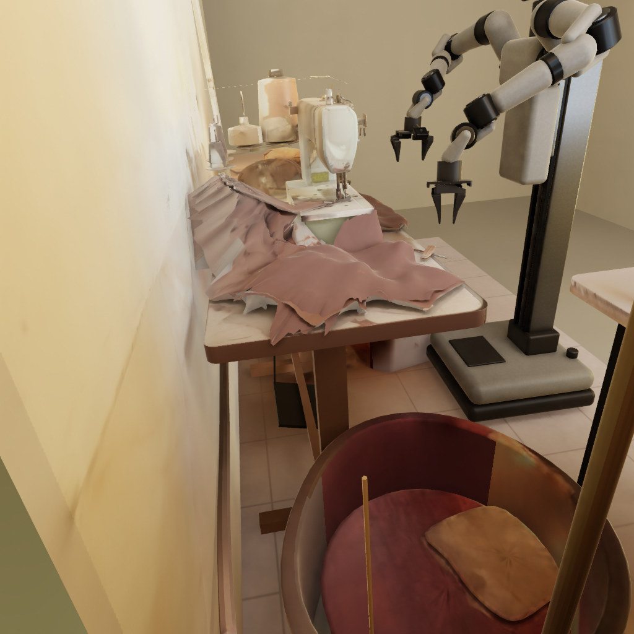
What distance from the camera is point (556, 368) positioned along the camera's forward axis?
173.2cm

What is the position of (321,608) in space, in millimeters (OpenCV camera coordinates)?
(10, 740, 1196)

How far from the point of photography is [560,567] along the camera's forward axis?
0.488 m

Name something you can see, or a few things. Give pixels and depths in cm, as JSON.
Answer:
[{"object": "white sewing machine", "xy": [324, 160], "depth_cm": 115.3}]

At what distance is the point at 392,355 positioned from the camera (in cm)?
207.1

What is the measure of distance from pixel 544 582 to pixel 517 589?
63 millimetres

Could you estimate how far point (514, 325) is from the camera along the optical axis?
6.151ft

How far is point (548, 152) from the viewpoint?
1.458 m

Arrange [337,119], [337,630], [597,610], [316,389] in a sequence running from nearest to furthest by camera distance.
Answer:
[597,610], [337,630], [337,119], [316,389]

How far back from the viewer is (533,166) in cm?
147.2

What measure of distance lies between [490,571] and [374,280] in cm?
70.3

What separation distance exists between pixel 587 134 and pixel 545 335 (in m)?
0.711

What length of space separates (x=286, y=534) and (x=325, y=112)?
3.073 ft

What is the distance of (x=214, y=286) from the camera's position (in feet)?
3.360

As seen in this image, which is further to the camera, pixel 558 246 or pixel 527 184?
pixel 558 246

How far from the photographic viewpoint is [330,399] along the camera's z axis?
1225 millimetres

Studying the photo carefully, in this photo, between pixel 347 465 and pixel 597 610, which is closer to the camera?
pixel 597 610

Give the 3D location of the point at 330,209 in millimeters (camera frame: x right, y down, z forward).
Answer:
(35, -267, 1171)
